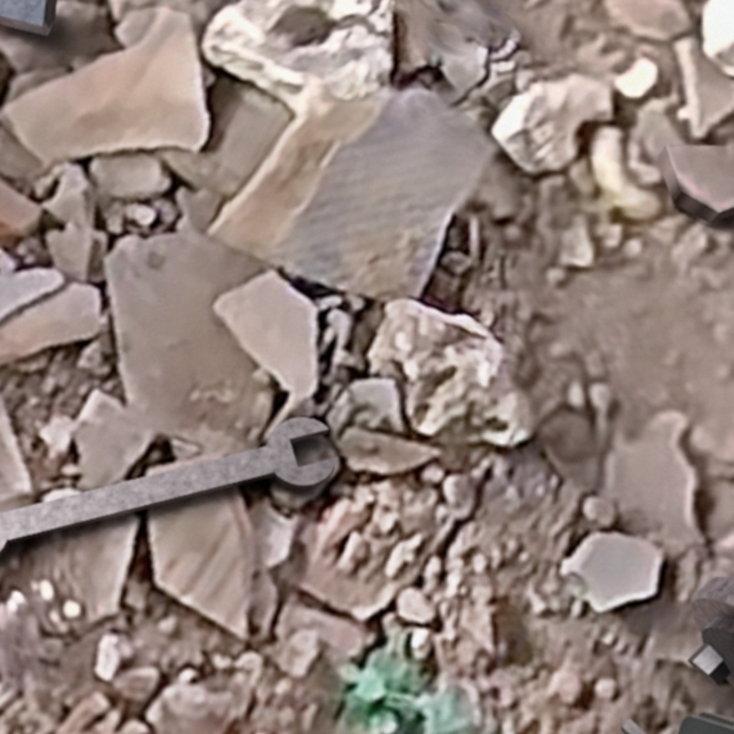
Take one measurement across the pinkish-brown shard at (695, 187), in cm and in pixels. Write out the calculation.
Physical size: about 2.6 cm
Endpoints: (695, 146), (695, 215)
Apparent size = 215 - 146 = 69 px
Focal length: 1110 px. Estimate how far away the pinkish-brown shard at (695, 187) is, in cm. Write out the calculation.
Distance = focal length * physical size / apparent size = 1110 * 2.6 / 69 = 41.8 cm
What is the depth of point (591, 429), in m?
0.371
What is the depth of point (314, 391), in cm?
36.8
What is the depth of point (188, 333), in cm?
37.3
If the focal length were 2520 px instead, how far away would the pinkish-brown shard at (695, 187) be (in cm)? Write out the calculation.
Distance = focal length * physical size / apparent size = 2520 * 2.6 / 69 = 95.0 cm
